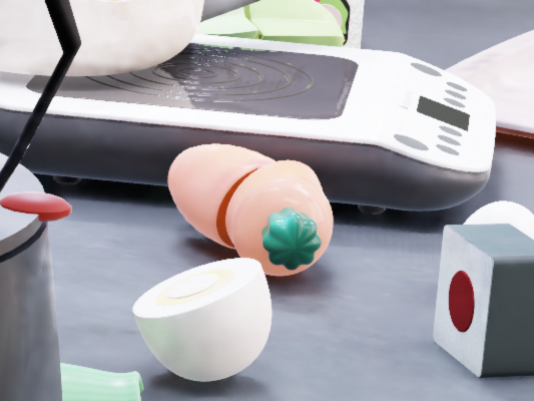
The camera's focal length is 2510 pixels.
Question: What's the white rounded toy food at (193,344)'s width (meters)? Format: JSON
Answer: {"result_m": 0.037}

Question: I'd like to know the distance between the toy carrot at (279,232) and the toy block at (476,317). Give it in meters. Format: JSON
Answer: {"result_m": 0.084}

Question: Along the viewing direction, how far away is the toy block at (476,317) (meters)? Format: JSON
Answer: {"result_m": 0.726}

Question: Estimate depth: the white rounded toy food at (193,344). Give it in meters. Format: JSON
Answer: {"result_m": 0.686}

